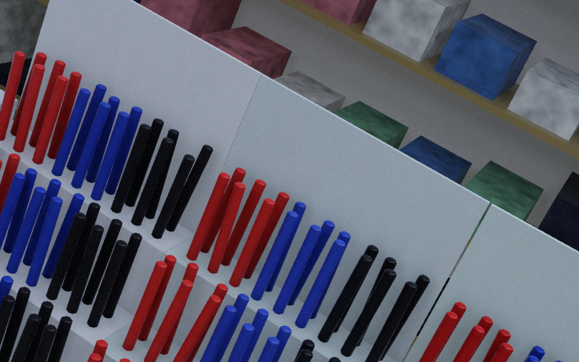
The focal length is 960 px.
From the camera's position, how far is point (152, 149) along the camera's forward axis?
83.4 cm

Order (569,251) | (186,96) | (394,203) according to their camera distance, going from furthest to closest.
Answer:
(186,96) → (394,203) → (569,251)

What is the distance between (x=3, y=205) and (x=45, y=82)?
0.140m

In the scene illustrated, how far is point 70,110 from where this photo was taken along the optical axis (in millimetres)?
858

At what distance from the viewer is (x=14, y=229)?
2.728ft

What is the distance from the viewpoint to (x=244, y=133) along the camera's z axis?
81.4cm

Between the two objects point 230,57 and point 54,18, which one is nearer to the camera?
point 230,57

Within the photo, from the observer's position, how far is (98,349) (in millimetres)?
739

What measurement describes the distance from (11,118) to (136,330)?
26.4 centimetres

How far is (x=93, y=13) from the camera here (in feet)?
2.795

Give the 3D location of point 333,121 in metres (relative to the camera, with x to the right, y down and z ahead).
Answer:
(0.036, -0.048, 0.778)

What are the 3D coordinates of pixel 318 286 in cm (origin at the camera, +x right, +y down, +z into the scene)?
(2.3, 8.4, 76.8)

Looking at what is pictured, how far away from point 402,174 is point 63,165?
0.985ft

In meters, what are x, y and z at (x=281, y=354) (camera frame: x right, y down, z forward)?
(-0.007, 0.137, 0.756)

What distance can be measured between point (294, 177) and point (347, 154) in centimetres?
5.2

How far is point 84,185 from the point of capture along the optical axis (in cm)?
85.6

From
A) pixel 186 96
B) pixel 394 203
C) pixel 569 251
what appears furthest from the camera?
pixel 186 96

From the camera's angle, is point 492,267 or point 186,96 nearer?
point 492,267

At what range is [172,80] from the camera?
833 millimetres

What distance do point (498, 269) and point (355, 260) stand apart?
0.118 m

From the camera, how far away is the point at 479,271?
0.753 metres

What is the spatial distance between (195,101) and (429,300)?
0.852 feet

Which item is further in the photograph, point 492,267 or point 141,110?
point 141,110
